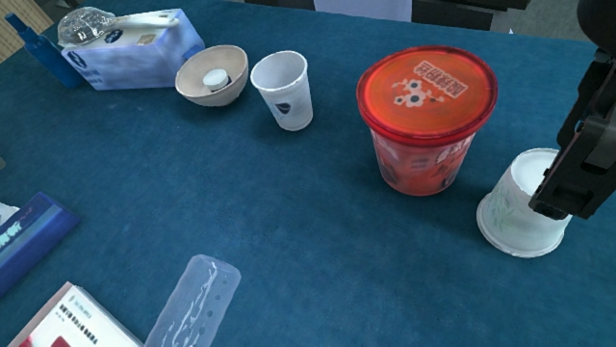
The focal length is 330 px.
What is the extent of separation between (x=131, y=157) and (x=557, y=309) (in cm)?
55.9

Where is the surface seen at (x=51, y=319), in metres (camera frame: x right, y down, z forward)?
(-0.286, 0.162, 0.366)

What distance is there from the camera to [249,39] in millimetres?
626

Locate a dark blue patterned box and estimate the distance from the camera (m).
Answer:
[32,222], 0.421 m

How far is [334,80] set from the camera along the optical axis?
508mm

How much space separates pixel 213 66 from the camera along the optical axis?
0.557 m

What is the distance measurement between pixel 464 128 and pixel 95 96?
65.8 cm

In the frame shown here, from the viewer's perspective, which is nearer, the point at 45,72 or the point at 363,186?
the point at 363,186

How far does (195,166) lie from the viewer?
472mm

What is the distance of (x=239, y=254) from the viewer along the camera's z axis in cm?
37.8

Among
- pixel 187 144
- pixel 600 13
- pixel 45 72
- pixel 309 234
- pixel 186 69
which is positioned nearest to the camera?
pixel 600 13

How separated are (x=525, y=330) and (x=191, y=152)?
44.6 centimetres

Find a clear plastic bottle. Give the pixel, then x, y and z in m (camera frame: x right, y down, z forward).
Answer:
(202,296), at (-0.098, 0.114, 0.305)

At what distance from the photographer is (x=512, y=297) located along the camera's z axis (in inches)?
11.62

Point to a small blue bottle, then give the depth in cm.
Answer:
[70, 78], 65.2 cm

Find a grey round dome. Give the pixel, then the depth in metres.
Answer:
[83,22], 0.542 metres

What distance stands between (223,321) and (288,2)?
2.543 ft

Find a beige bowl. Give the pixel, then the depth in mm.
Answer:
(187, 80), 535 mm

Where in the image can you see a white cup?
(294, 108)

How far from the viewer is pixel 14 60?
2.642 ft

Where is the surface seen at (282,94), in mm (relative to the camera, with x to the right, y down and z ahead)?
(-31, -96, 402)

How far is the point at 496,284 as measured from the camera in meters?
0.304

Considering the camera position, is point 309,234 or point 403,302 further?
point 309,234
